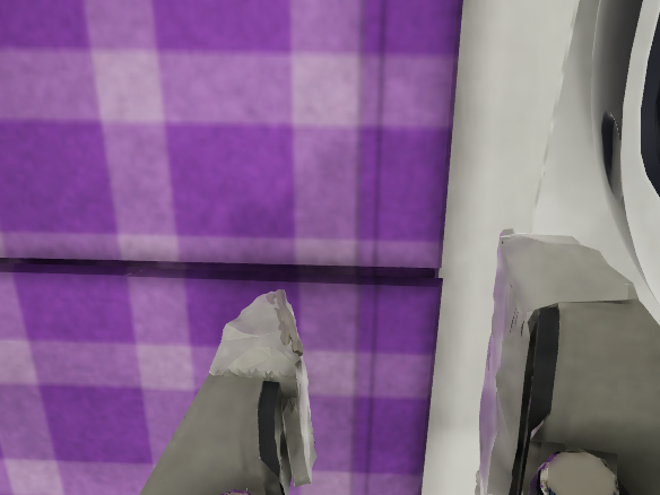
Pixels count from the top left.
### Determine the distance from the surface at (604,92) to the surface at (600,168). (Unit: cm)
The distance is about 8.3 centimetres.

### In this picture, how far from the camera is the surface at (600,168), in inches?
It's about 24.9 inches away.

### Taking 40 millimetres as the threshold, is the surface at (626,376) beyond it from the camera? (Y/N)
Y.

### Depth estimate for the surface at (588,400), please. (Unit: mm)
Close to 84 millimetres.

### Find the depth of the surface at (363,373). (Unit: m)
I'd say 0.183 metres.

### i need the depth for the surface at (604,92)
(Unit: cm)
About 57.2 centimetres.

